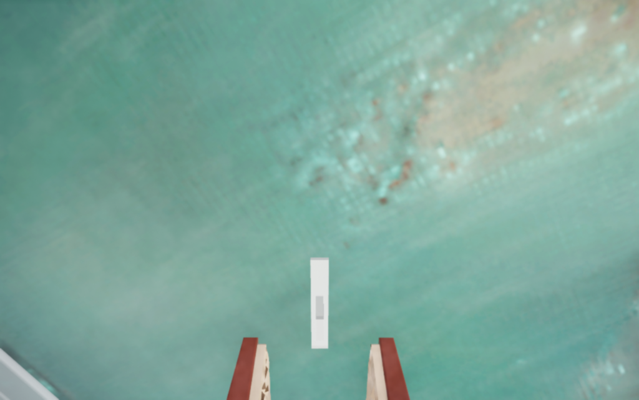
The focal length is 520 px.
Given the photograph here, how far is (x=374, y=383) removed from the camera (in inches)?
4.44

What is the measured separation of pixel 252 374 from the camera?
11.3 centimetres

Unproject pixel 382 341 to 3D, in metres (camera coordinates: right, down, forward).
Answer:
(0.015, 0.033, 0.122)

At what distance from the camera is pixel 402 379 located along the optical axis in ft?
0.366

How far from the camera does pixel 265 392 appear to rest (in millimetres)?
119

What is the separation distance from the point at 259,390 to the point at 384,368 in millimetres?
28

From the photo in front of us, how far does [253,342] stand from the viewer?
4.79 inches

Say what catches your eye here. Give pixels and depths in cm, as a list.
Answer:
- white rectangular strip [321, 295]: 15.3 cm

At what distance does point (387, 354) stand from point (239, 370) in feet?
0.110

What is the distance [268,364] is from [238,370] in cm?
1.0

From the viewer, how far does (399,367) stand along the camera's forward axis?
115 millimetres

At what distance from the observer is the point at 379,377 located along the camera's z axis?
0.113 meters

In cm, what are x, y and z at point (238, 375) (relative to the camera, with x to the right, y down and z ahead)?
(-1.8, 3.8, 11.3)

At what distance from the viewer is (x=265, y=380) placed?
0.388 feet
